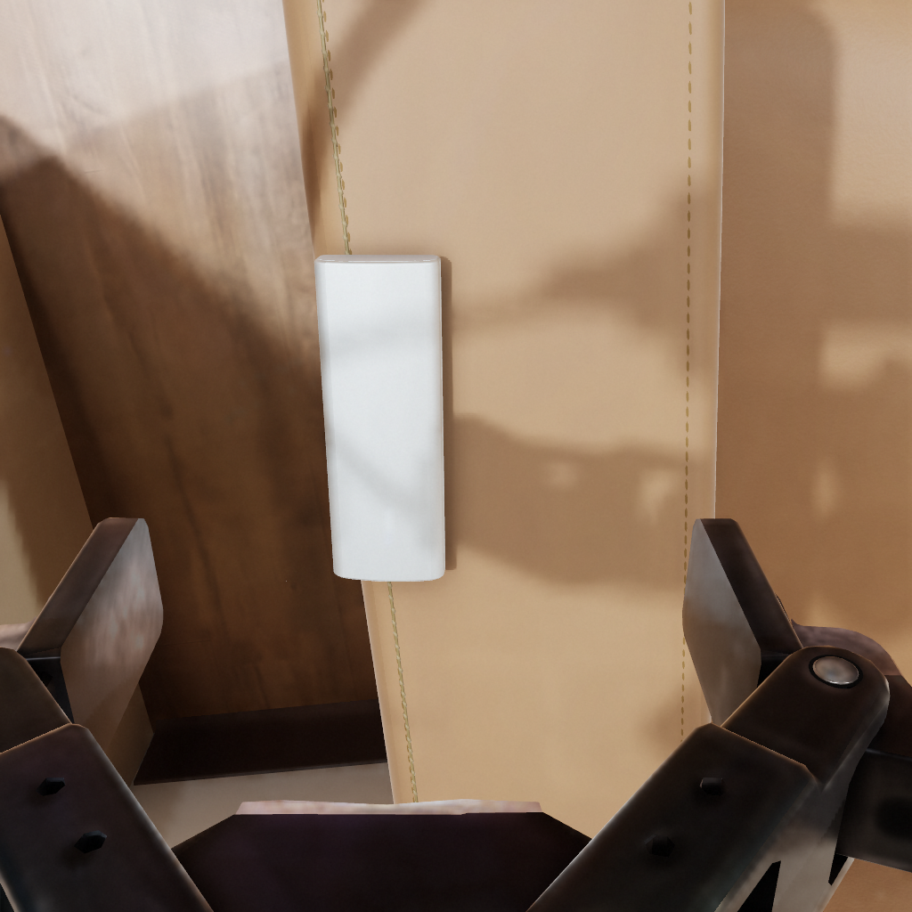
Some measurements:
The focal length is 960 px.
Looking through the camera, the spot at pixel x=737, y=223 is about 469 mm away.
In the plane normal to the approach direction, the tool must move to align with the spot at pixel x=796, y=205 by 170 mm right and 4 mm up.
In the pointing direction, the distance still to close between the jaws and the spot at pixel x=796, y=205 is 324 mm.
